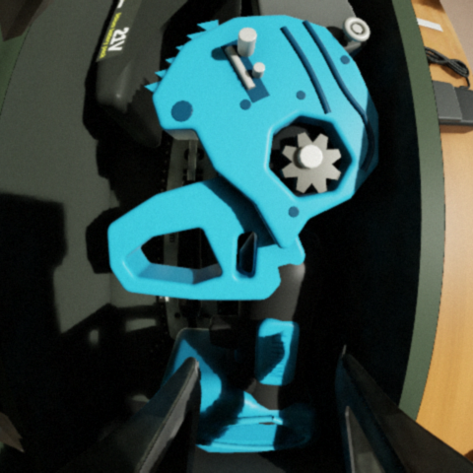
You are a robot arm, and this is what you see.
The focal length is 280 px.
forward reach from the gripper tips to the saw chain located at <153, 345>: 6 cm
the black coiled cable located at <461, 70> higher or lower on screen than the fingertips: Higher
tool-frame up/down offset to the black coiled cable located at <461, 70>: Up by 15 cm
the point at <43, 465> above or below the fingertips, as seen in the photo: Below
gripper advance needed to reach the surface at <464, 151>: 17 cm
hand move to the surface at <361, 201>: Right by 4 cm, up by 5 cm and forward by 6 cm
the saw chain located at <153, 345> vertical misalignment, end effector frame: Down by 6 cm
